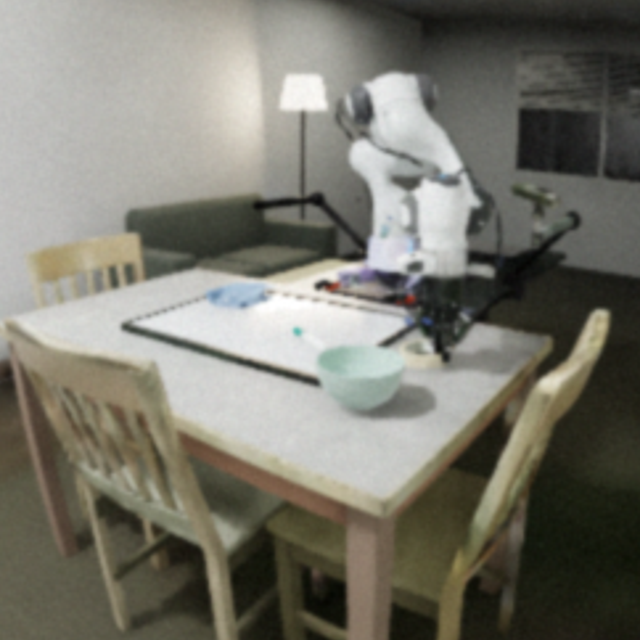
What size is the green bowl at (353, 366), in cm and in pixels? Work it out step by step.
Actual size ~ 13.4 cm
Edges: (317, 376), (401, 376)
Size in the image = 401 - 317 = 84 px
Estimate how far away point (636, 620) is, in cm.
136.2
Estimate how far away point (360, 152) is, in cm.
165.8
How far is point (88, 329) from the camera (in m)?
1.32
